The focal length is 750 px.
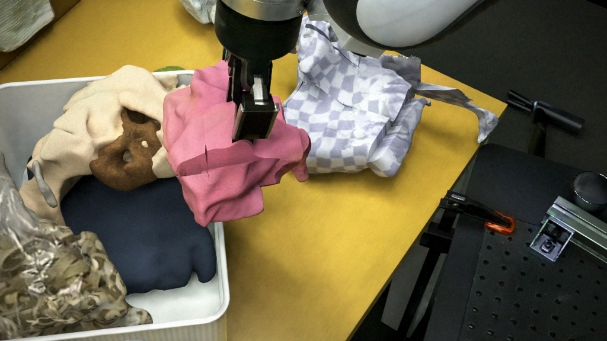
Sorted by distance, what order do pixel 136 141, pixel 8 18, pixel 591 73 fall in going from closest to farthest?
pixel 136 141
pixel 8 18
pixel 591 73

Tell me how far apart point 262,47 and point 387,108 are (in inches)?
19.01

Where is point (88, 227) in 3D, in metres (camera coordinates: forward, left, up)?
(0.998, 0.287, -0.075)

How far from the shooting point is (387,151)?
1061mm

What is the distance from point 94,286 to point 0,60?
20.54 inches

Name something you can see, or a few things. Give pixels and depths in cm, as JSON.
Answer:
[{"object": "black stand", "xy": [553, 116], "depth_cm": 216.3}]

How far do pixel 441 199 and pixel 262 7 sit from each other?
0.561m

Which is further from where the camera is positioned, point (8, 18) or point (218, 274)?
point (8, 18)

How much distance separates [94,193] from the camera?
1.035 m

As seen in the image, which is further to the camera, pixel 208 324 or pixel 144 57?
pixel 144 57

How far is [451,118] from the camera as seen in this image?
3.973ft

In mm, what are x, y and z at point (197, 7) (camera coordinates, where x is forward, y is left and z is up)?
(1249, 177, 271)

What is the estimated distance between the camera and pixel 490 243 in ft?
3.430

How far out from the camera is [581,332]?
967 mm

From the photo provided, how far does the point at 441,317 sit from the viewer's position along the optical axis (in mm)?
986

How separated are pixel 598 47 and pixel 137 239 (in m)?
1.912

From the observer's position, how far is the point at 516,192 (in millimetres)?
1118

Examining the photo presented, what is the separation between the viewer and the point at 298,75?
3.773 feet
